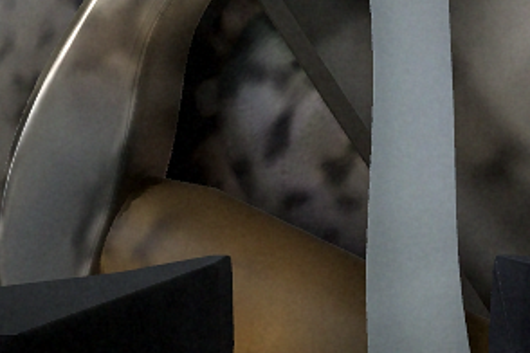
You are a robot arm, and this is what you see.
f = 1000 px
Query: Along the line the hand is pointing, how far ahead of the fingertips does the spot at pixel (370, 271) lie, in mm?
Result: Around 23 millimeters forward.
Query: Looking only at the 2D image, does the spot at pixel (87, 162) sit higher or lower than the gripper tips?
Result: The spot at pixel (87, 162) is higher in the 2D image.
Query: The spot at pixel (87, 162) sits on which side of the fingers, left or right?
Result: Left, that's it.
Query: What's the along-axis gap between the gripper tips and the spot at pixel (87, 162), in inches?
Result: 1.5 inches forward.
